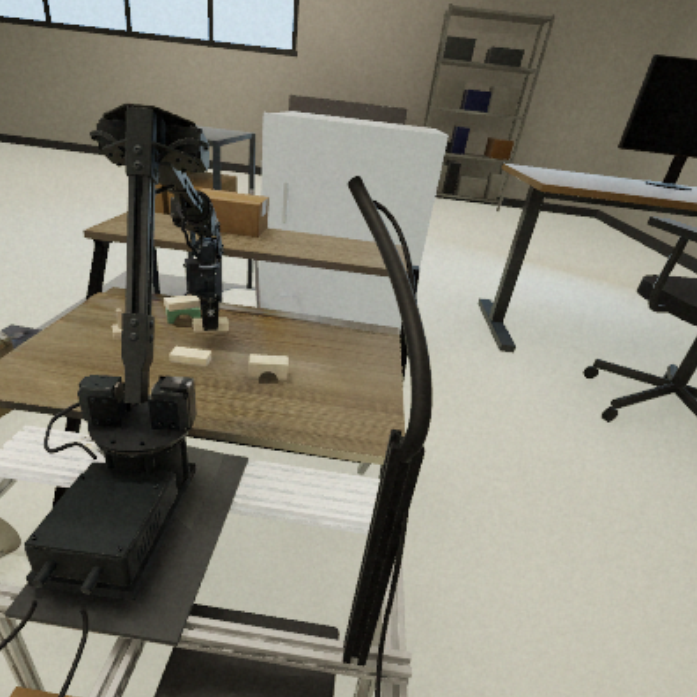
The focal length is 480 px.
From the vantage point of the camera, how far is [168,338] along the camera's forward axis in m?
0.846

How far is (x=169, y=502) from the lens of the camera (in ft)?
1.513

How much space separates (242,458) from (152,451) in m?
0.151

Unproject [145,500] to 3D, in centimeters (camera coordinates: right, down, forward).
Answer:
(-19.5, 14.6, 42.5)

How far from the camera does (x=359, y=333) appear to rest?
0.975 metres

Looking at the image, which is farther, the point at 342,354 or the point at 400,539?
the point at 342,354

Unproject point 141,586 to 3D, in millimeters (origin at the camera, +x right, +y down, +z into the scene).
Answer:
(-193, 222, 403)

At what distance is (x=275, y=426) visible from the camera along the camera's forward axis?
0.650 metres

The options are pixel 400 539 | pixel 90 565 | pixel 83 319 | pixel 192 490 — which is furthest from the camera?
pixel 83 319

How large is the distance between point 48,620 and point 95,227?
2.550ft

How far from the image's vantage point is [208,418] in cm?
64.7

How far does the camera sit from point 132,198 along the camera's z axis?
1.532ft

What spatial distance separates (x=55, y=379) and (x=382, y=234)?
0.575 m

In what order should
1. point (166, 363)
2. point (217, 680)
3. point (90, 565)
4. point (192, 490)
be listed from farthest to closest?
point (166, 363), point (192, 490), point (217, 680), point (90, 565)

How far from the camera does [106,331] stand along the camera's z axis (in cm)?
83.9

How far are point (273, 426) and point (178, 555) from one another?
237mm

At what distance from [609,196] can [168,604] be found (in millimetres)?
2136

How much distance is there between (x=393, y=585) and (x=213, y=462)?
1.083 feet

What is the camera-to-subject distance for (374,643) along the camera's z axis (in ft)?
1.643

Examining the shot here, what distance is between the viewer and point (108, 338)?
2.679 feet

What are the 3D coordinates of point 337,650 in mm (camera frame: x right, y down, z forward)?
(-12, 268, 388)

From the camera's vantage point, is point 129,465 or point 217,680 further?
point 129,465
